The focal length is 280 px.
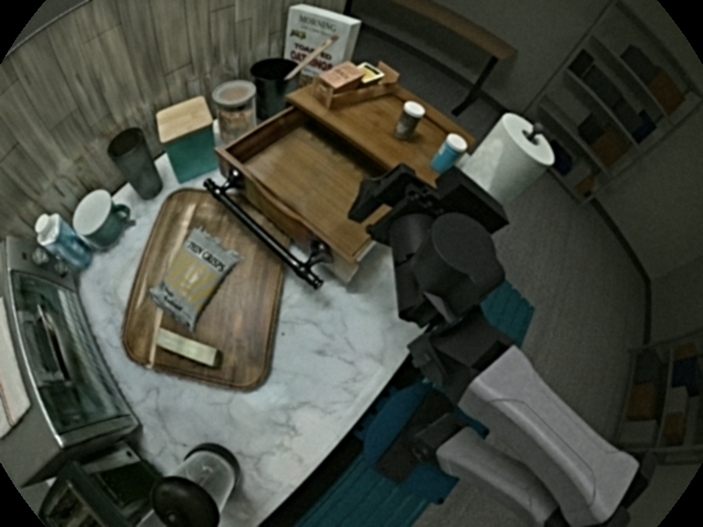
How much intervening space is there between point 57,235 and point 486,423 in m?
0.727

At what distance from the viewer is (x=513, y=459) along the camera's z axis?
23.8 cm

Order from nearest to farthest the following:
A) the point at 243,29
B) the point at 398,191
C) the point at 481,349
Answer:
the point at 481,349 → the point at 398,191 → the point at 243,29

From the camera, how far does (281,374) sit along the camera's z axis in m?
0.469

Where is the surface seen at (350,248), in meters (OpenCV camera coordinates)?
(-0.003, -0.030, 0.548)

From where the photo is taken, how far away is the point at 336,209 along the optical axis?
1.884 feet

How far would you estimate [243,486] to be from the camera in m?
0.368

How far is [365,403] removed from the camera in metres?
0.480

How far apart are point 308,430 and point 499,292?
0.632 metres

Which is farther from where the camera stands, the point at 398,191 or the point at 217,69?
the point at 217,69

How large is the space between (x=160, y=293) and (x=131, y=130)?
1.159ft

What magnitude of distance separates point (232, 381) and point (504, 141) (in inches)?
26.90

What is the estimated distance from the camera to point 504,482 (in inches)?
8.32

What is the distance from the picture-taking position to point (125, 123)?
422mm

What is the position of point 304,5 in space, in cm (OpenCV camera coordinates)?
(-13.3, -72.9, 53.6)

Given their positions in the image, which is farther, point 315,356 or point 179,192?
point 179,192

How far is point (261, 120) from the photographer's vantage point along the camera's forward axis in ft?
2.232
